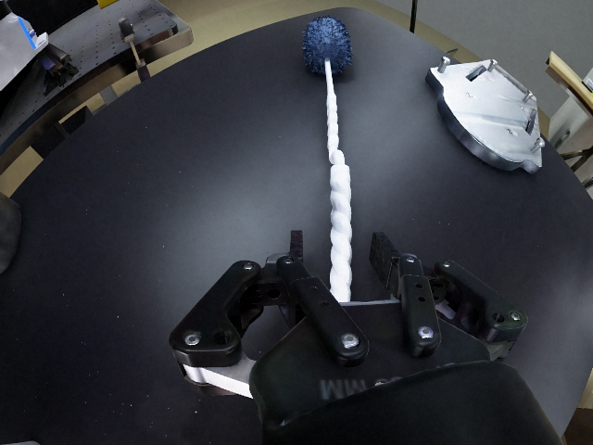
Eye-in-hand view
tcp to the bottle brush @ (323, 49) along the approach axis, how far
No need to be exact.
14 cm
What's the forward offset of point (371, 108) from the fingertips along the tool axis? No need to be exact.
12 cm
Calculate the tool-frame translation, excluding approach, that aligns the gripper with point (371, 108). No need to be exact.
Right 5 cm; up 10 cm
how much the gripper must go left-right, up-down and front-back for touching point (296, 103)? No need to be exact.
Left 2 cm; up 10 cm; forward 12 cm
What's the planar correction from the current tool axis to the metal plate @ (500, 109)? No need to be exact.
Right 25 cm; up 12 cm
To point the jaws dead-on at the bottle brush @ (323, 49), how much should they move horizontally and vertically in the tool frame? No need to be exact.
Right 1 cm; up 16 cm
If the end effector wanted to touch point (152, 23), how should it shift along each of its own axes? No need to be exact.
Left 26 cm; up 27 cm; forward 23 cm
